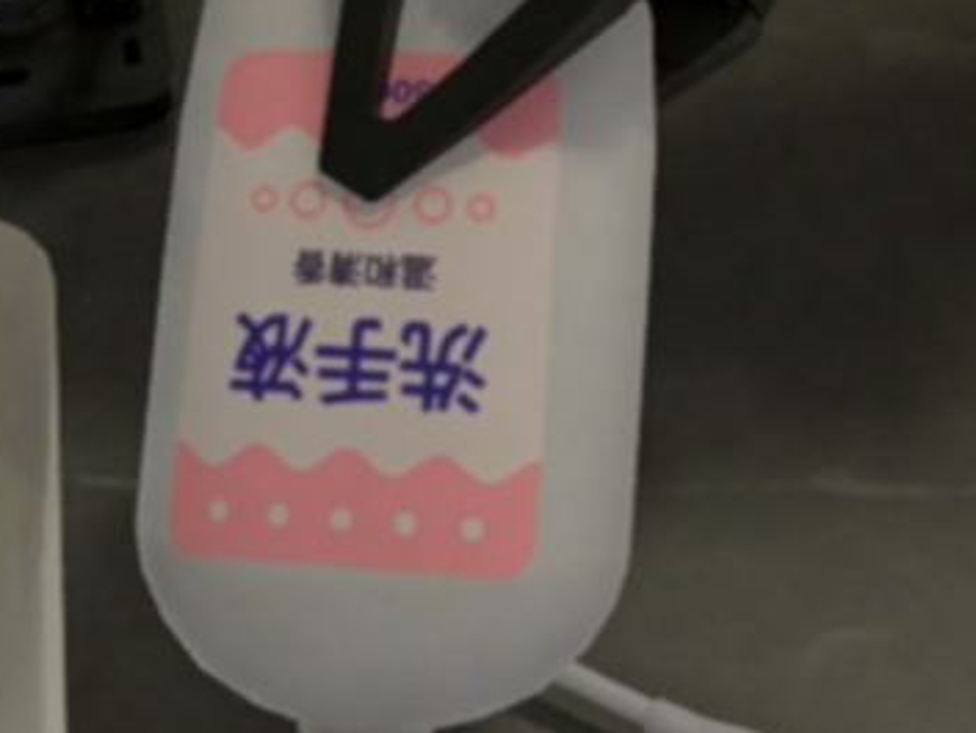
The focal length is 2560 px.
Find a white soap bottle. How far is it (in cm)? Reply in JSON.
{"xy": [443, 430], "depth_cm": 46.1}
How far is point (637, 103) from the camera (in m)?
0.484
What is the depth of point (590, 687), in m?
0.567
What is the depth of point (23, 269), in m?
0.670
